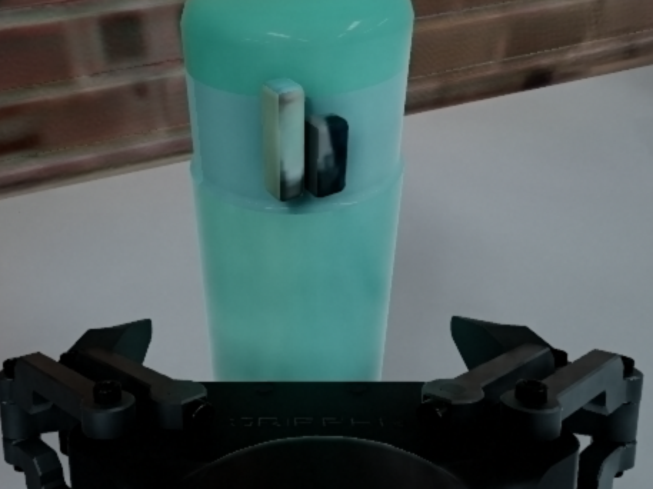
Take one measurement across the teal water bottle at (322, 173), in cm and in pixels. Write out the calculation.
True size ~ 6.2 cm
Endpoints: (190, 173), (402, 173)
Size in pixels = 402 - 190 = 212 px
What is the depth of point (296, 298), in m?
0.182
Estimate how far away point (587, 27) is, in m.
0.692
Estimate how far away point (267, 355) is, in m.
0.198
